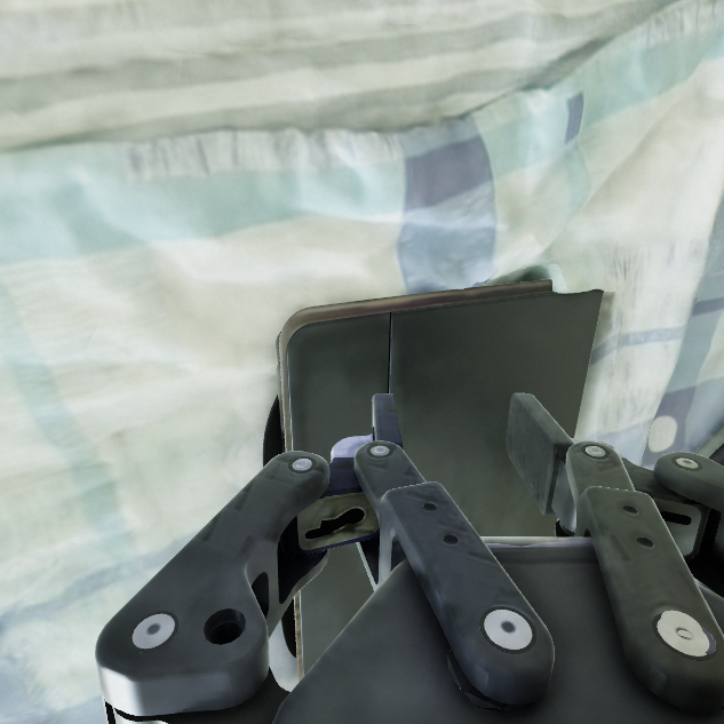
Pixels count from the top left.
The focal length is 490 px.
Less than 50 cm between the lens and the spot at (646, 124)? (Y/N)

Y.

Less than 5 cm between the lens and the spot at (150, 586)? (Y/N)

N.

Less than 70 cm between the lens and the spot at (553, 343)? (Y/N)

Y.

Less than 30 cm between the lens and the spot at (350, 170)? (Y/N)

Y.

Less than 20 cm between the lens and the spot at (480, 66)? (Y/N)

N.

Less than 12 cm between the lens and the spot at (659, 110)? (Y/N)

N.

What's the camera's distance to the spot at (184, 531)?

Approx. 27 cm.

Can you measure the spot at (150, 586) to the spot at (646, 124)?

Approx. 34 cm.

